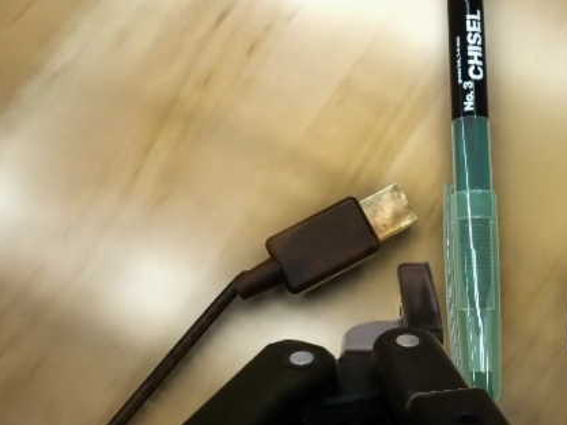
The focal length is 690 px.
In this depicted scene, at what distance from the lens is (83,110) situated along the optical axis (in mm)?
208

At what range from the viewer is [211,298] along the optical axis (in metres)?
0.193

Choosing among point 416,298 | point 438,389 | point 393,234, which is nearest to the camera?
point 438,389

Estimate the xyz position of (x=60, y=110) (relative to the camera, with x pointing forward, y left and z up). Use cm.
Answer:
(20.8, 6.5, 3.0)

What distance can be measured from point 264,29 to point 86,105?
5.7cm

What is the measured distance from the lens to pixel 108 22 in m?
0.213

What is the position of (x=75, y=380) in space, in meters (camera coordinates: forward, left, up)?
(0.192, 0.056, -0.046)

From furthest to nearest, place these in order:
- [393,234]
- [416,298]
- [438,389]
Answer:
1. [393,234]
2. [416,298]
3. [438,389]

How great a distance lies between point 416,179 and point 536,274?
42mm

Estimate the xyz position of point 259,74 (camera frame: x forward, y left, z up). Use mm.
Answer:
(205, 7, 41)

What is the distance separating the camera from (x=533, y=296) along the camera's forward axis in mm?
184

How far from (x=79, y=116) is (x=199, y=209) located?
0.046m

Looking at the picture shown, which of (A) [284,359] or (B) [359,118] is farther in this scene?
(B) [359,118]

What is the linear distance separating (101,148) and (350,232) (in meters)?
0.077

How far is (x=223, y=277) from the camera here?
19.4 cm

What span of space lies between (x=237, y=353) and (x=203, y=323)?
0.042 feet

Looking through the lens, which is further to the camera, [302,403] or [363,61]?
[363,61]

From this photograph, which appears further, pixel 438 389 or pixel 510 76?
pixel 510 76

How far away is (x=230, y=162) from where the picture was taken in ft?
0.657

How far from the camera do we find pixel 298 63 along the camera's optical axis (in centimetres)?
20.5

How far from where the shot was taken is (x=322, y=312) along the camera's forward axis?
189 mm

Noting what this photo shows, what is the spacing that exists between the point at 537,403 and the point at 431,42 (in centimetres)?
10.7

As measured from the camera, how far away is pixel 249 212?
197 millimetres
